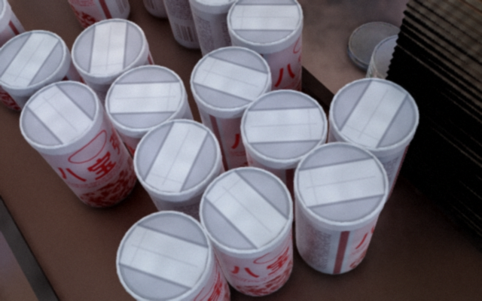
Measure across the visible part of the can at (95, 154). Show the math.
Real size: about 13.0 cm
Edges: (37, 91), (130, 192)
Size in pixels = sqrt((130 - 37)^2 + (192 - 91)^2) = 137 px
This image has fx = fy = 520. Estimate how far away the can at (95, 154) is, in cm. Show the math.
Depth = focal length * real size / size in pixels = 520 * 13.0 / 137 = 49.3 cm
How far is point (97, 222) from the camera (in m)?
0.502
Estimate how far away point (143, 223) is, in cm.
36.7
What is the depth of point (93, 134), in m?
0.416
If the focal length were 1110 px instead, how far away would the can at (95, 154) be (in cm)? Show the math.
Depth = focal length * real size / size in pixels = 1110 * 13.0 / 137 = 105.3 cm
